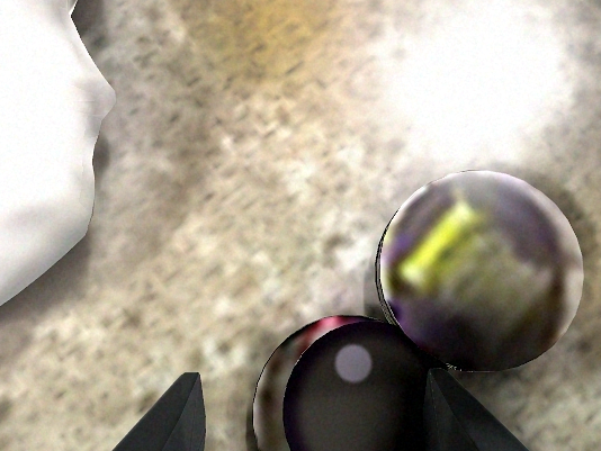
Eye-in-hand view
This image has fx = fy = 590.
point (394, 442) compared to point (549, 56), nearer: point (394, 442)
Euclidean distance point (394, 442) to point (463, 342): 2.3 centimeters
farther from lens, point (463, 342) or point (163, 406): point (463, 342)
depth at point (101, 400): 12.0 centimeters
less depth (point (344, 143) vs point (143, 448)): point (143, 448)
